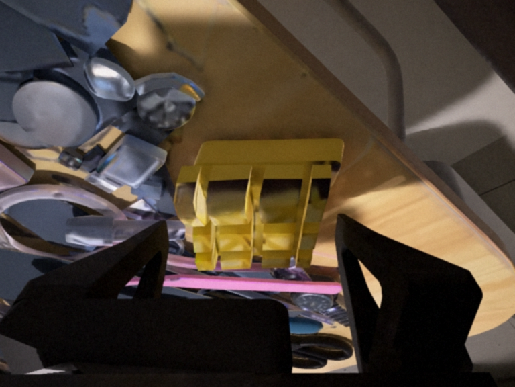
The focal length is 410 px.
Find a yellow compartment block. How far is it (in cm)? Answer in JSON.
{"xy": [234, 195], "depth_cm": 15.4}
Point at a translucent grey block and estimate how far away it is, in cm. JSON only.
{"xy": [127, 162], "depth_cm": 16.4}
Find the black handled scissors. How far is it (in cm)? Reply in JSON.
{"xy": [302, 349], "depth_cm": 33.9}
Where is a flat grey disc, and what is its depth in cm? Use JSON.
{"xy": [53, 123], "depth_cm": 14.7}
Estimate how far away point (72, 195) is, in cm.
18.2
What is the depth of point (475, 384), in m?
0.083
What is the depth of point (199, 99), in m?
0.146
